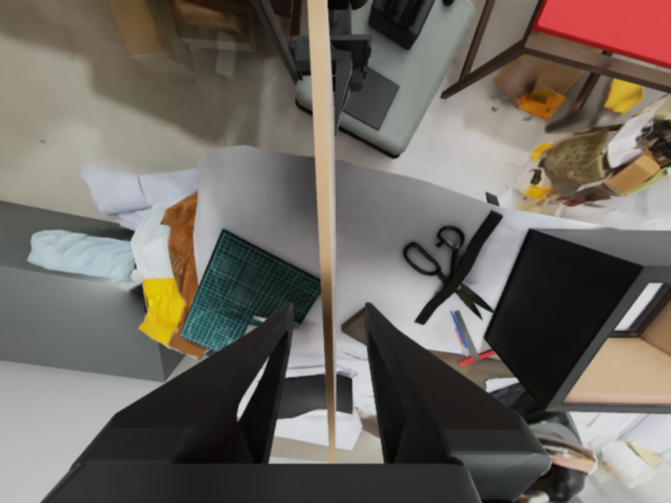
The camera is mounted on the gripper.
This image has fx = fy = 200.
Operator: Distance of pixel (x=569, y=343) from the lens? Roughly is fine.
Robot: About 30 cm from the camera.
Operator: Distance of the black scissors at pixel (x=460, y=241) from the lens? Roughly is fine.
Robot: About 37 cm from the camera.
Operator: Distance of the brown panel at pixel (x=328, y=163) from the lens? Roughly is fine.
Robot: About 9 cm from the camera.
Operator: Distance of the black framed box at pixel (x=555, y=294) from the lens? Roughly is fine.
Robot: About 32 cm from the camera.
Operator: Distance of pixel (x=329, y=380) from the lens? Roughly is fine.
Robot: About 15 cm from the camera.
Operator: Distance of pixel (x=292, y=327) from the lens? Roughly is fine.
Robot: About 11 cm from the camera.
